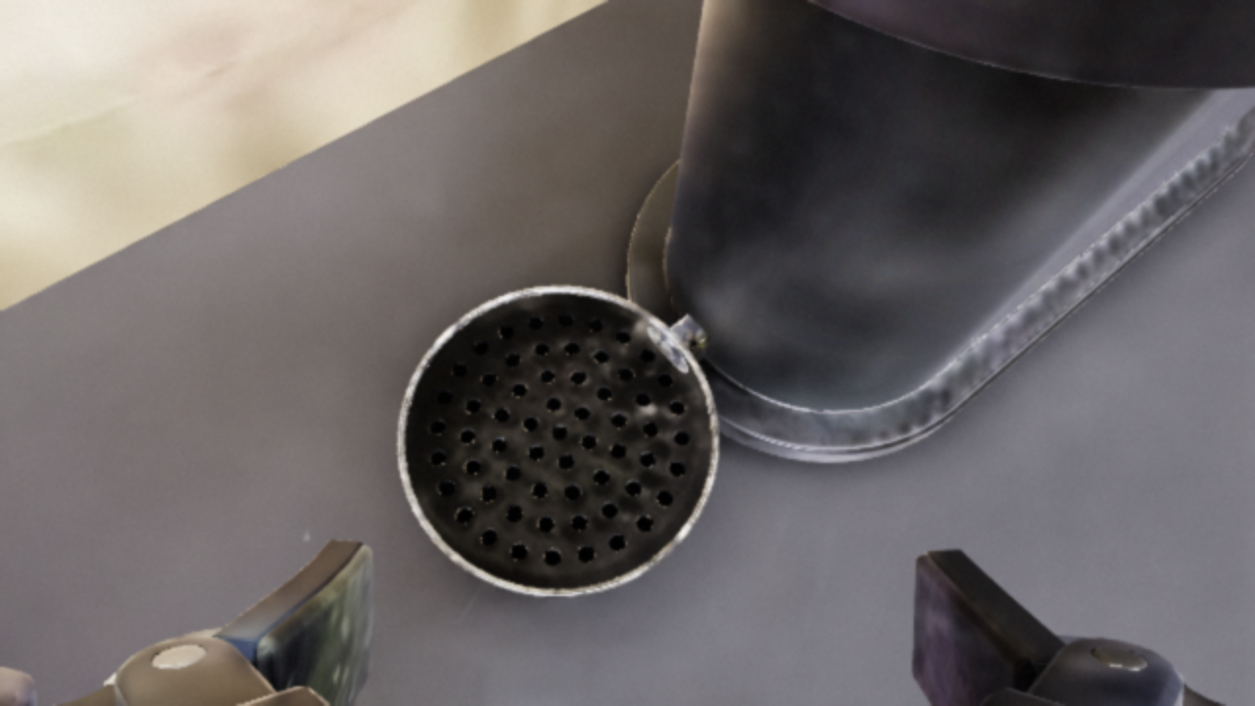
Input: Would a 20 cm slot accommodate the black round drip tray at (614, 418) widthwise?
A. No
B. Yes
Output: B
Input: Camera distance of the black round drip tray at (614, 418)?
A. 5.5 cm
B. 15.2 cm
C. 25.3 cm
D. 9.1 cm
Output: C
